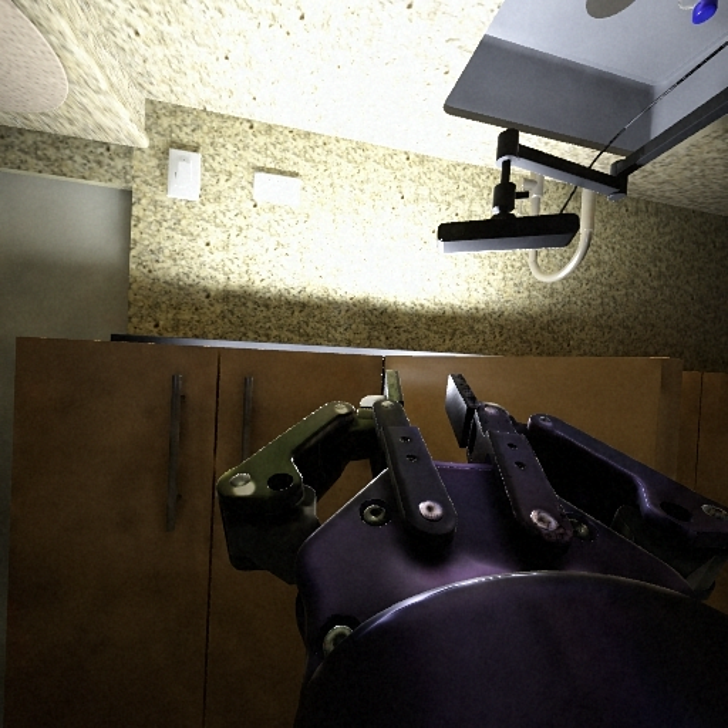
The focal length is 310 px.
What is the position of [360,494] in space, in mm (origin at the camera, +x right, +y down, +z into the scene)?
(-1, 35, 85)

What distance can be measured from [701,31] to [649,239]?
0.53 meters

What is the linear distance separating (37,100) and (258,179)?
0.41 metres

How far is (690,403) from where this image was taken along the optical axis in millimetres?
721

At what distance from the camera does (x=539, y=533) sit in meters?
0.07

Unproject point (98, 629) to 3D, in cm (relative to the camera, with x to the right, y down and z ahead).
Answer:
(-40.0, 40.0, 47.1)

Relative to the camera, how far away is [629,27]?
0.73m

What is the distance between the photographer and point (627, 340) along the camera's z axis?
42.02 inches

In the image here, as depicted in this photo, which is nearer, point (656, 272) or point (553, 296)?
point (553, 296)

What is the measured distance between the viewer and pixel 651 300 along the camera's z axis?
1086mm

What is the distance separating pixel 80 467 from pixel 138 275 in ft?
1.56

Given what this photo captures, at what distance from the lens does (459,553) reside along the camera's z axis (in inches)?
2.71

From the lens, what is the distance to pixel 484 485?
0.294 feet

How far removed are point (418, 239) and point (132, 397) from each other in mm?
775

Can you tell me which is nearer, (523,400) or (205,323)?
(523,400)

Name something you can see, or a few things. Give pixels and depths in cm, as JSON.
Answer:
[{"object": "cabinet door", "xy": [103, 519], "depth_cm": 46.9}]

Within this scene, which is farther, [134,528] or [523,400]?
[134,528]

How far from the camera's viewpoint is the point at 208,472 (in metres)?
0.50
